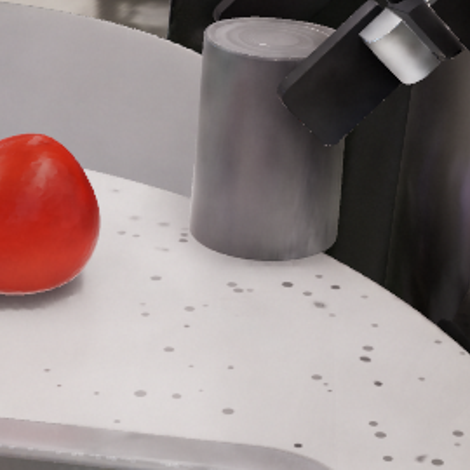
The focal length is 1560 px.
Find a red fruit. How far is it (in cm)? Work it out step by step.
Location: (47, 192)
Edge pixels: (33, 134), (33, 294)
Apparent span = 294 - 134 = 160 px
True span ≈ 4.1 cm
Depth = focal length · true span / apparent span = 1560 · 4.1 / 160 = 40.0 cm
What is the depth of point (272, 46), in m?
0.438
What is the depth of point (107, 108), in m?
0.819
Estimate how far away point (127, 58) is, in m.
0.900
